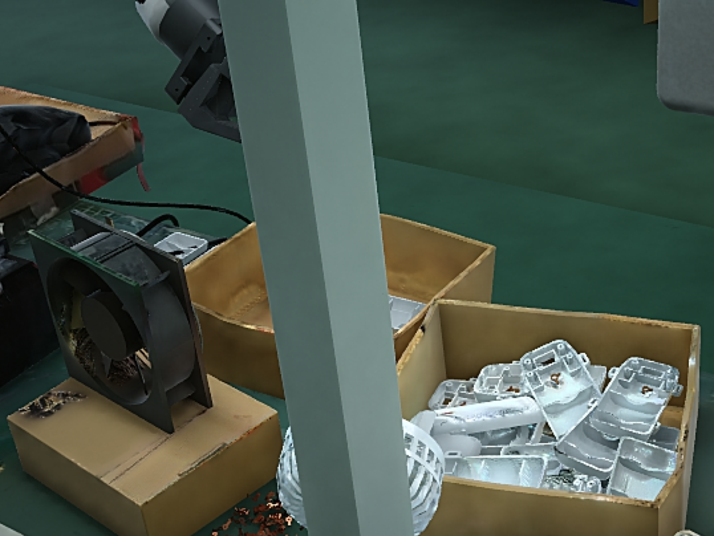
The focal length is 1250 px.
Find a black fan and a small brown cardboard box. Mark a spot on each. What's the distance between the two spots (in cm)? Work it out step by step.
Black fan: pixel (93, 307), depth ≈ 84.5 cm
Small brown cardboard box: pixel (97, 475), depth ≈ 82.1 cm
Difference in the image plane ≈ 11.2 cm
Depth difference = 84.5 - 82.1 = 2.4 cm
Distance = √(difference in the image plane² + depth difference²) = √(11.2² + 2.4²) = 11.5 cm
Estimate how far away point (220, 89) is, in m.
0.843
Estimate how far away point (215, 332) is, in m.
0.960
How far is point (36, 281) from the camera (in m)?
1.010
